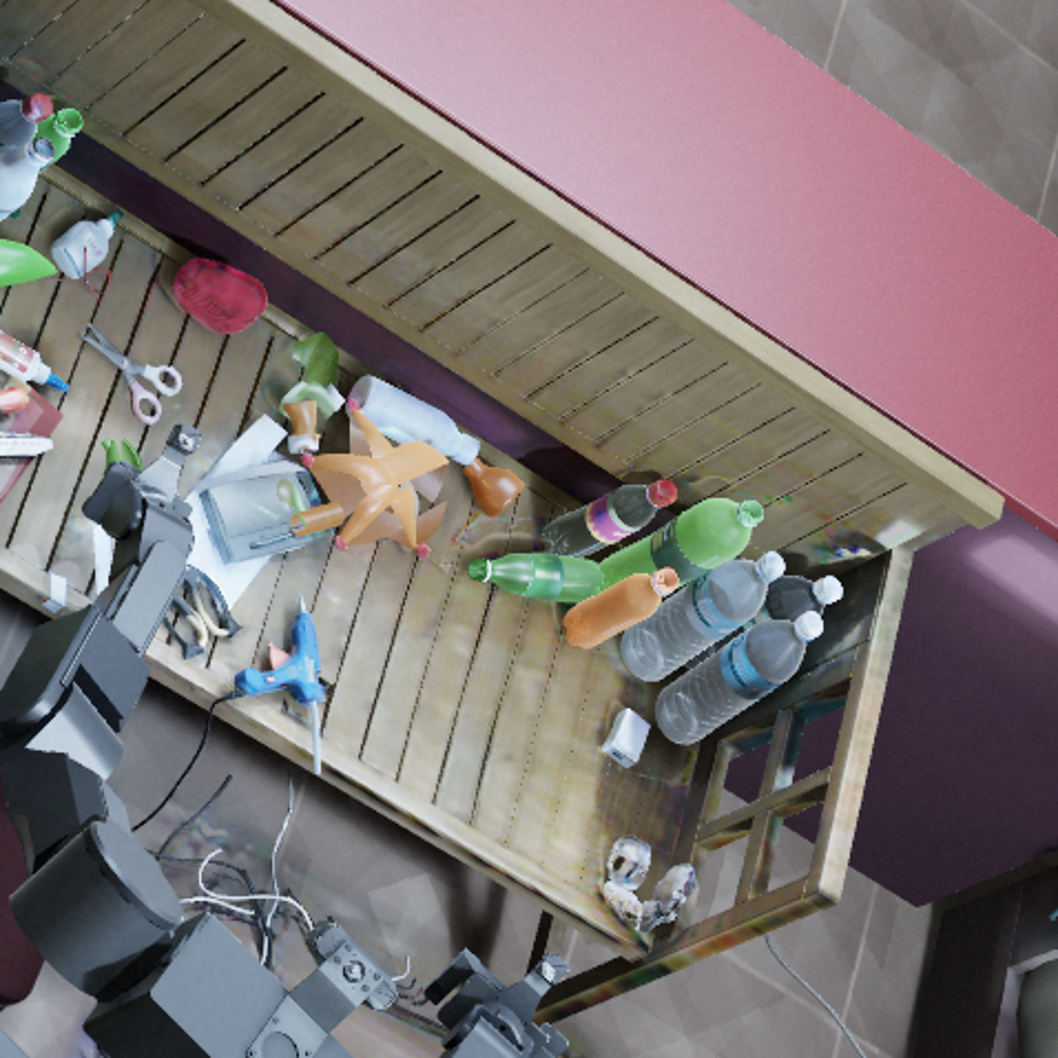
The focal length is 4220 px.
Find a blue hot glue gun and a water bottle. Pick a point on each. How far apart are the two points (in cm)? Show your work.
Blue hot glue gun: at (302, 662), depth ≈ 454.7 cm
Water bottle: at (747, 654), depth ≈ 472.1 cm
Gap across the image ≈ 49.6 cm
Depth gap = 472.1 − 454.7 = 17.4 cm
Distance = √(gap across the image² + depth gap²) = √(49.6² + 17.4²) = 52.6 cm
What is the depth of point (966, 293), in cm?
476.7
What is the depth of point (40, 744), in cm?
403.3
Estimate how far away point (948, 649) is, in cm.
498.4
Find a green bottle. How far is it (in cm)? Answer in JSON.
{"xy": [547, 583], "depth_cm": 476.7}
